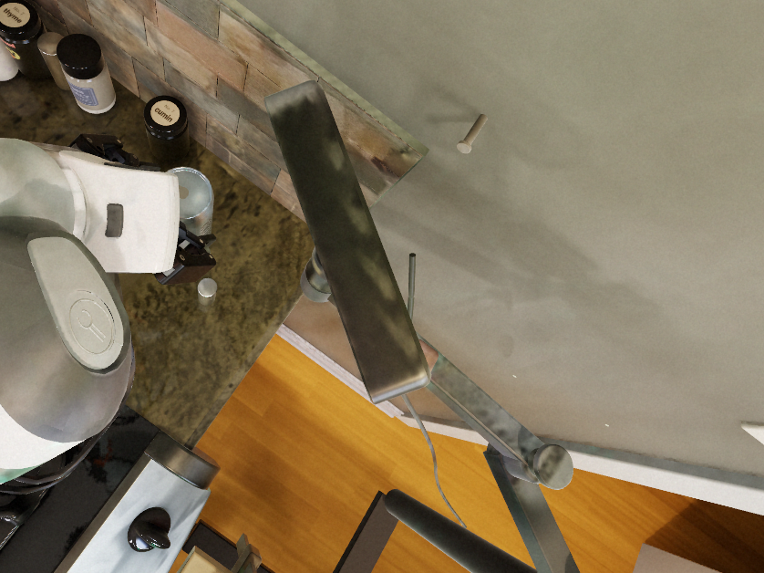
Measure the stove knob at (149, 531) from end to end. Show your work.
Actual size ≈ 4.5 cm
Endpoints: (149, 508), (149, 550)
Size in pixels = 550 - 508 = 42 px
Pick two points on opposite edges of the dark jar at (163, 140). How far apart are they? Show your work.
Actual size ≈ 4.7 cm
Endpoints: (148, 141), (189, 139)
Size in pixels = √((189 - 148)² + (141 - 139)²) = 41 px
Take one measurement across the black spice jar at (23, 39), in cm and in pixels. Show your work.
Actual size ≈ 5.0 cm
Endpoints: (6, 49), (44, 27)
Size in pixels = √((44 - 6)² + (49 - 27)²) = 44 px
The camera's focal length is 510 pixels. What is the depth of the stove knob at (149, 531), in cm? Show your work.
Depth = focal length · actual size / size in pixels = 510 · 4.5 / 42 = 54.6 cm
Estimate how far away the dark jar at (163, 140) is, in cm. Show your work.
Depth = focal length · actual size / size in pixels = 510 · 4.7 / 41 = 58.5 cm
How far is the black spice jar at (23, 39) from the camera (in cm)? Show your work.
Depth = focal length · actual size / size in pixels = 510 · 5.0 / 44 = 58.0 cm
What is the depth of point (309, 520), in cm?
142.6
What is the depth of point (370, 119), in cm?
41.5
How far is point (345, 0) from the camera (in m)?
0.34
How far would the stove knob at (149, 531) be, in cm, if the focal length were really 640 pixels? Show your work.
Depth = focal length · actual size / size in pixels = 640 · 4.5 / 42 = 68.6 cm
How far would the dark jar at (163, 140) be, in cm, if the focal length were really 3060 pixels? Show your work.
Depth = focal length · actual size / size in pixels = 3060 · 4.7 / 41 = 350.8 cm
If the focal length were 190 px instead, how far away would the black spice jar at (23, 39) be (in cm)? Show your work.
Depth = focal length · actual size / size in pixels = 190 · 5.0 / 44 = 21.6 cm
